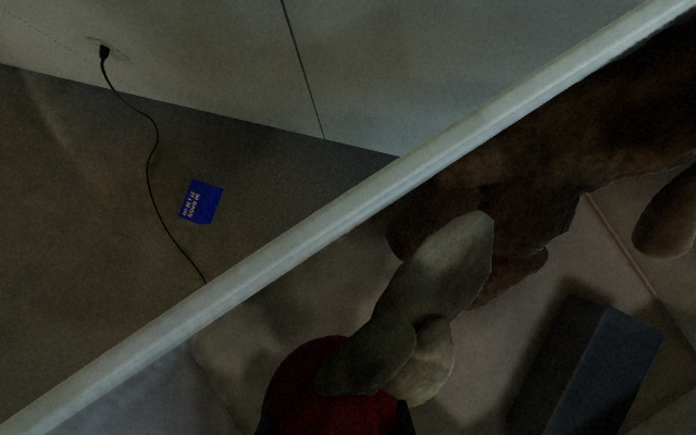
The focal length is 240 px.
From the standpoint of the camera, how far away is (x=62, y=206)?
131.0 cm

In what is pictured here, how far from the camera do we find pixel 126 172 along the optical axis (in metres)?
1.310

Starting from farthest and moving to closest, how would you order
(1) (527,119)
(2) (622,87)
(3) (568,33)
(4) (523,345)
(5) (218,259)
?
(5) (218,259) > (3) (568,33) > (4) (523,345) > (1) (527,119) > (2) (622,87)

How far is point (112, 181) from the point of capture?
4.298 feet

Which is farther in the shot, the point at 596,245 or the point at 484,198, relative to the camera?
the point at 596,245

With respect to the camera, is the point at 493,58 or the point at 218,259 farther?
the point at 218,259

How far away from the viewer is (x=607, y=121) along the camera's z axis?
10.9 centimetres

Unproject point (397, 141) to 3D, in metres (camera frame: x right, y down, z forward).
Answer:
(0.228, -0.348, 1.092)

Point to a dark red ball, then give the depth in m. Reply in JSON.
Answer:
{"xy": [359, 375], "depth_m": 0.097}

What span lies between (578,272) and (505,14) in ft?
1.450

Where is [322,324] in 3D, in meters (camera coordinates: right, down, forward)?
(-0.022, 0.093, 0.207)

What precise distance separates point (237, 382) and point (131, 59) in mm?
1236

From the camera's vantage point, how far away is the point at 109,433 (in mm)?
133

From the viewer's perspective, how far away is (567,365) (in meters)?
0.179

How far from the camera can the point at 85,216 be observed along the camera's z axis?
130.9 centimetres

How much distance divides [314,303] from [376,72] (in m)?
0.636

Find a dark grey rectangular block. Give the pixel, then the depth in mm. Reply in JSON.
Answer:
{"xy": [580, 396], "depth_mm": 174}

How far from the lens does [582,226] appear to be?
206mm

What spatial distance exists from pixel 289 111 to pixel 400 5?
700 millimetres
